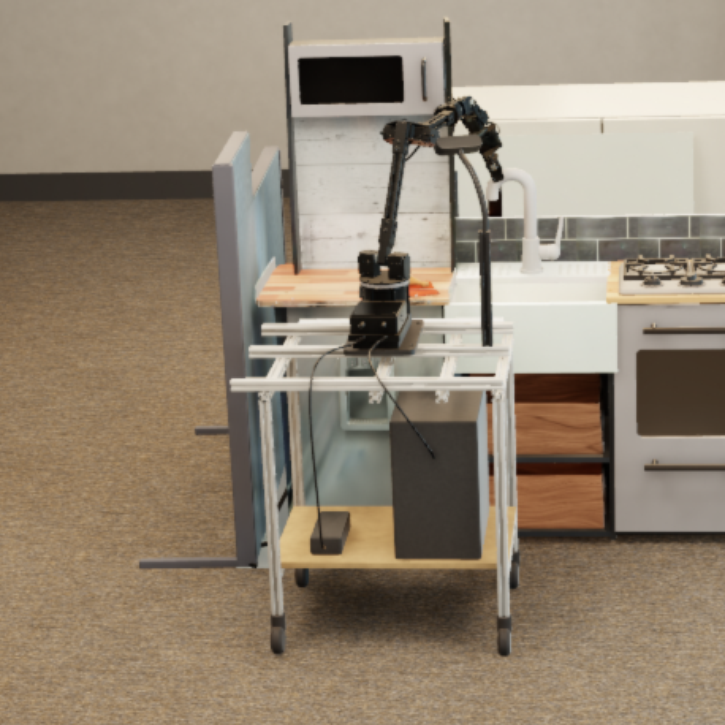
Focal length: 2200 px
Say the depth of the tap spout located at (x=491, y=189). Answer: Around 14.8 ft.
Estimate the distance between the camera and the oven door located at (x=711, y=448). Answer: 14.6 ft or so.
What's the z-distance of the surface at (x=135, y=524) from the camera? Answer: Roughly 15.6 ft.
The microwave door located at (x=412, y=87) — depth? Answer: Roughly 14.8 ft.
Depth reading at the surface at (x=53, y=637)? Answer: Estimated at 13.9 ft.
Report the depth value at the surface at (x=388, y=613). Answer: The surface at (x=388, y=613) sits about 14.0 ft away.
I want to know how far the surface at (x=652, y=721) is from the camera. Answer: Approximately 12.4 ft.
What is the distance between the camera and the surface at (x=89, y=409)? Answer: It's 18.2 ft away.
